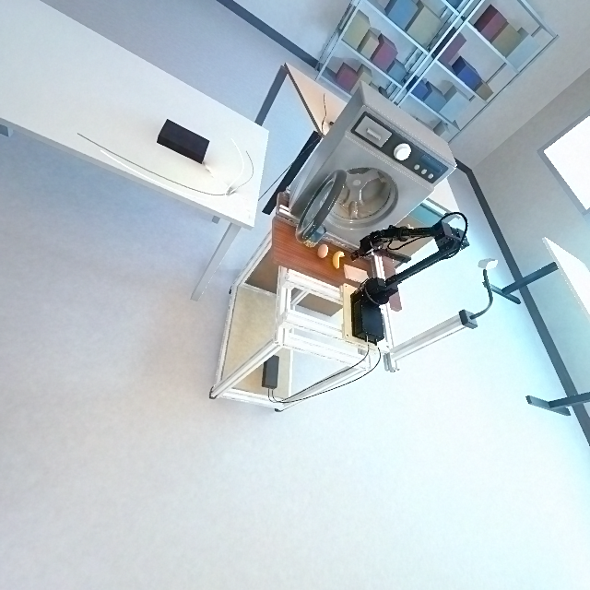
(1) How far does the washing machine door near (x=309, y=225) lie from the point of view of this shot, in millimeters? Tell me briefly.
Solution: Maybe 927 millimeters.
(2) How far off is the spot at (x=433, y=147) from whoever took this picture, in millimeters? Answer in a sentence.
Solution: That's 1011 millimeters.
(3) camera to the spot at (x=360, y=296) longer than camera to the spot at (x=439, y=225)?
Solution: Yes.
(4) The spot at (x=206, y=209): less than 2000 millimeters from camera?
Solution: Yes.
